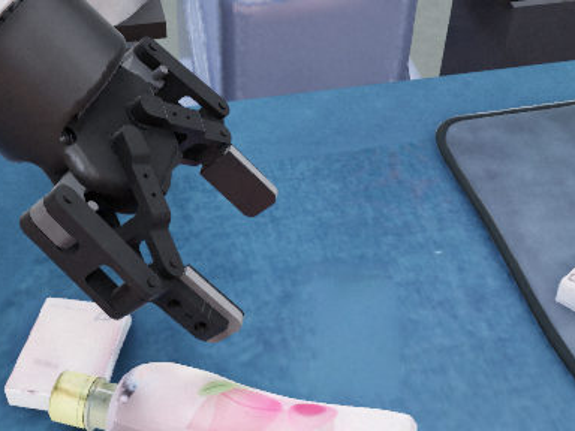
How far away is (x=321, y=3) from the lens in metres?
0.927

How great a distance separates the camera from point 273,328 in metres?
0.630

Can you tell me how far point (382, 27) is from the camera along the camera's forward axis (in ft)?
3.164

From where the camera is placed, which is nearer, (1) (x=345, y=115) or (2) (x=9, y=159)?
(2) (x=9, y=159)

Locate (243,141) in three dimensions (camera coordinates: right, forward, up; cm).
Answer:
(-3.6, 77.0, 6.1)

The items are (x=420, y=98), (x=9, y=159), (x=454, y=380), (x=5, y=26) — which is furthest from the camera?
(x=420, y=98)

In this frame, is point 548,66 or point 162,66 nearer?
point 162,66

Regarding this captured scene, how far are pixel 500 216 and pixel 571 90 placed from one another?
0.634ft

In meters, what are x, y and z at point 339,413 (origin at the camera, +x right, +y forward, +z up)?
(0.028, 0.512, -0.108)

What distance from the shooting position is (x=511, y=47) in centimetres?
97.0

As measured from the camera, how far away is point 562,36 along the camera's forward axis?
97.6 cm

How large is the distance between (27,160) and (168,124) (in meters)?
0.071

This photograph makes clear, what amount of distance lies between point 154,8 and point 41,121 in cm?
52.9

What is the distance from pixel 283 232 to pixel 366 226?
62 mm

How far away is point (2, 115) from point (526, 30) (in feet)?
2.299

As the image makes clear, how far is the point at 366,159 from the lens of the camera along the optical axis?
29.86 inches

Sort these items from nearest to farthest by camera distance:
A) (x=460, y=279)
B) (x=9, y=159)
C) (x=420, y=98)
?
(x=9, y=159) < (x=460, y=279) < (x=420, y=98)

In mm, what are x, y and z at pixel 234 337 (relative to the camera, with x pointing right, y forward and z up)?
(-35, 623, -81)

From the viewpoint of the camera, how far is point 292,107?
2.640ft

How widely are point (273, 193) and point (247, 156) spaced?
278 millimetres

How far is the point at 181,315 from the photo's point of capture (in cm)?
40.3

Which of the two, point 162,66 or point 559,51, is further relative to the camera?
point 559,51

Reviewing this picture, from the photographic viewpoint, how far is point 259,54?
0.951 metres
